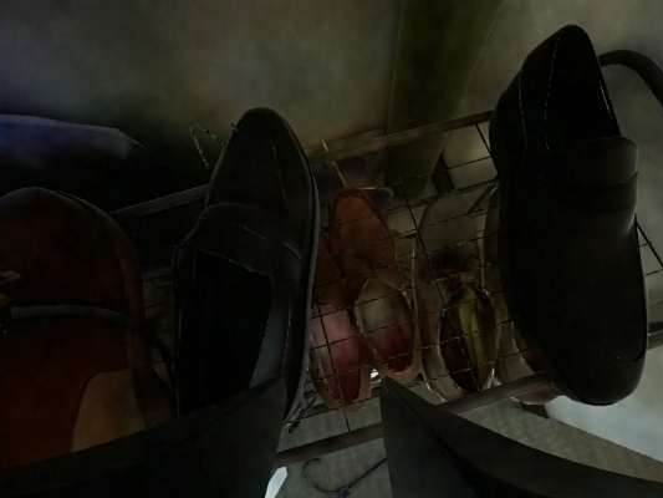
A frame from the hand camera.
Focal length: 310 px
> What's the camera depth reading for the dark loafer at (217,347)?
10.5 in
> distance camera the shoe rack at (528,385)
10.2 in
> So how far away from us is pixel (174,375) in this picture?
8.2 in
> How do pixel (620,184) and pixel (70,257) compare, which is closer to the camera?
pixel (620,184)
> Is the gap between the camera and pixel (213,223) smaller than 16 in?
yes
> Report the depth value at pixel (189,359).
9.5 in
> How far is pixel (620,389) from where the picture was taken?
8.3 in
